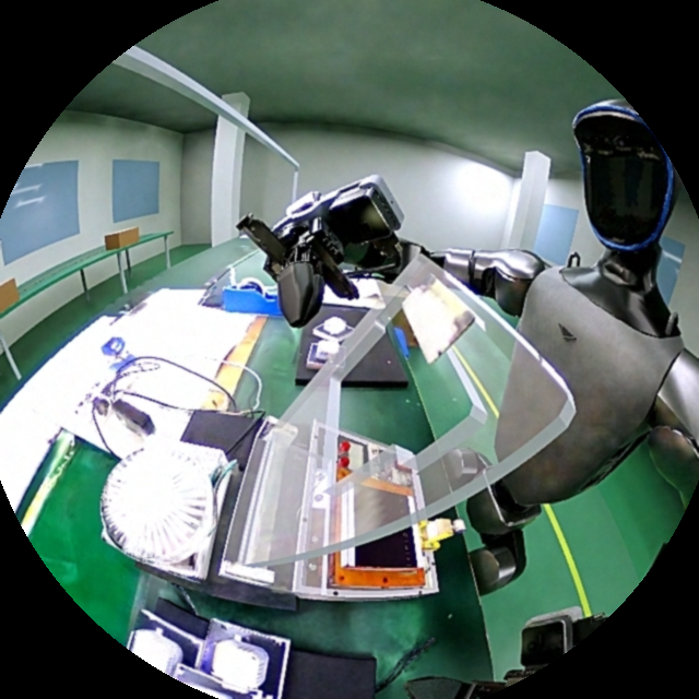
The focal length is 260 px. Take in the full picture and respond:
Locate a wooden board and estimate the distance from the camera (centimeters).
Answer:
(240, 353), 62.2 centimeters

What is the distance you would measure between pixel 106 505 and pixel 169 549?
0.09 meters

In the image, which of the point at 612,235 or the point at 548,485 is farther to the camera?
the point at 548,485

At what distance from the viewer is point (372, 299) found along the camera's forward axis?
99.5cm

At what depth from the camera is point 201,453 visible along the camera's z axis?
0.799ft

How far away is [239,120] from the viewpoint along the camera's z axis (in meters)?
0.91

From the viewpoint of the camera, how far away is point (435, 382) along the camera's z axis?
181.8 centimetres

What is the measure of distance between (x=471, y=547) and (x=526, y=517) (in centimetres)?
81.9

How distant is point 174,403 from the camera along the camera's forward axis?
434mm

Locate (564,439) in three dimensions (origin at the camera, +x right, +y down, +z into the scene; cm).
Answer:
(20.2, 8.5, 17.2)

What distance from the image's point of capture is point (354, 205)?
0.17m

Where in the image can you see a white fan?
(160, 516)

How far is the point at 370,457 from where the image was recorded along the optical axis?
0.995ft

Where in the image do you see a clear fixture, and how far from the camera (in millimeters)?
(513, 394), 47 millimeters

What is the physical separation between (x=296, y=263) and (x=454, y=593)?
430 mm

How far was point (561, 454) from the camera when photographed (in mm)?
176

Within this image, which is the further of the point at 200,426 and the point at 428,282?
the point at 200,426

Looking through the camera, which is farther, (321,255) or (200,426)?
(200,426)

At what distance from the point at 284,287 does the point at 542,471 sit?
31.4cm

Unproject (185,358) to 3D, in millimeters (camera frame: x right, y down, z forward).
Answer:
(-417, 24, 560)
